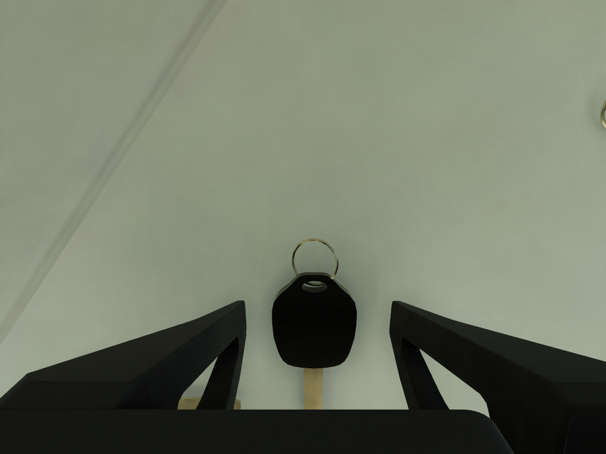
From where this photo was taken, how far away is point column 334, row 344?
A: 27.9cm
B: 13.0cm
B
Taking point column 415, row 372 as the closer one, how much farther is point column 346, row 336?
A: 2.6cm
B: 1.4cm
A
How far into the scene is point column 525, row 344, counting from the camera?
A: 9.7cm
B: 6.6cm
B
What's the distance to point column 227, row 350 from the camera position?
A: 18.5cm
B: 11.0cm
B
